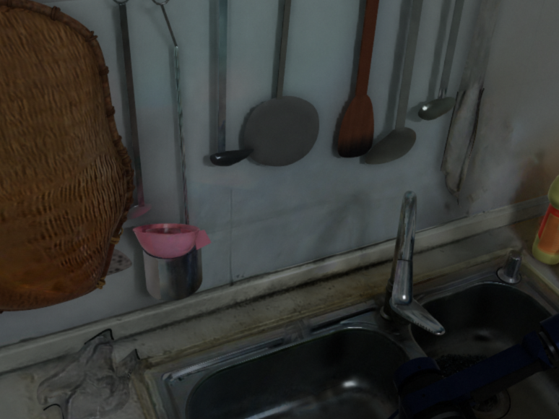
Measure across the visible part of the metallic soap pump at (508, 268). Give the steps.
True span ≈ 6.9 cm
Opposite edges: (507, 284), (511, 250)
Apparent span = √((511 − 507)² + (284 − 250)²) = 34 px
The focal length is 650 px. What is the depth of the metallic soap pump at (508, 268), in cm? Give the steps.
Distance from the camera = focal length × true span ÷ apparent span = 650 × 6.9 ÷ 34 = 131.9 cm
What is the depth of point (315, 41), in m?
1.01
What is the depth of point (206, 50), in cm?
93.9
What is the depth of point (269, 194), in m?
1.13
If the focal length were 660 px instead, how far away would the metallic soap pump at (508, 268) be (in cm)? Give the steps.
Distance from the camera = focal length × true span ÷ apparent span = 660 × 6.9 ÷ 34 = 133.9 cm
